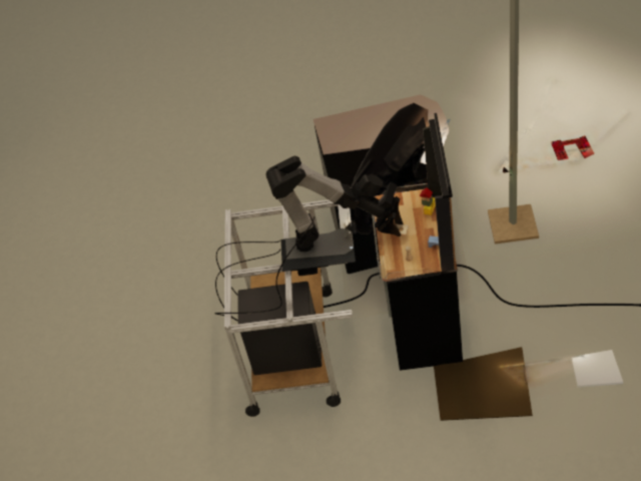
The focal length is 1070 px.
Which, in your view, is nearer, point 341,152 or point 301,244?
point 301,244

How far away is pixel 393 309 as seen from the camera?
12.248 ft

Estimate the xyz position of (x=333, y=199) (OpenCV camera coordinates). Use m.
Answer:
(0.041, -0.134, 3.556)

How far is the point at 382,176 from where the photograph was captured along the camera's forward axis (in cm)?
396.2

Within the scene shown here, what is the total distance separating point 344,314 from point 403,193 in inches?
22.22

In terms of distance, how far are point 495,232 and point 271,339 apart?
3.801 feet

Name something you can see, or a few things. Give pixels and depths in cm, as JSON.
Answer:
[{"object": "bin", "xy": [338, 161], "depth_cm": 409.5}]

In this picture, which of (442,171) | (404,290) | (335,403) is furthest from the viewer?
(335,403)

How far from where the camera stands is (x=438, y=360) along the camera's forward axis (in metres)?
3.971

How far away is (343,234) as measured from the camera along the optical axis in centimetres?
373.3

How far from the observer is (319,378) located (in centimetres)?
382.4

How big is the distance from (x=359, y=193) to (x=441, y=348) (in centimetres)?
71.3

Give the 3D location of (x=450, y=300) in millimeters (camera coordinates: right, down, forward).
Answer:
(449, 206, 3713)

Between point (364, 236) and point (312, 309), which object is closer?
point (312, 309)

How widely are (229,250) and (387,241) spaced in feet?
1.819

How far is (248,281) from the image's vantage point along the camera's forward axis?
4.188m

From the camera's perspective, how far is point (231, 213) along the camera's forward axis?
12.881 feet

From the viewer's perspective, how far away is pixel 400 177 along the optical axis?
13.051 feet
